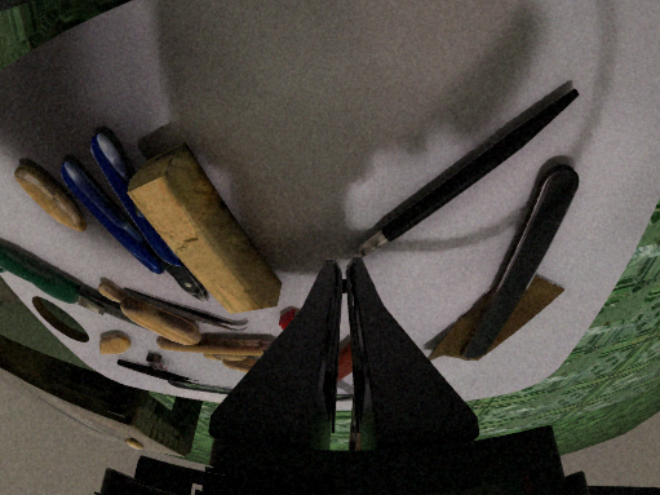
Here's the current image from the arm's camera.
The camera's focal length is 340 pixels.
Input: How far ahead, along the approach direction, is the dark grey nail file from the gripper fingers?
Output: 1 inch
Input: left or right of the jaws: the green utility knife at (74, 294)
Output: left
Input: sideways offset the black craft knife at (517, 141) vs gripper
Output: 3 inches right
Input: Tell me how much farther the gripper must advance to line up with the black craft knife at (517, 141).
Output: 1 inch
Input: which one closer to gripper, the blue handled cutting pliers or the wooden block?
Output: the wooden block
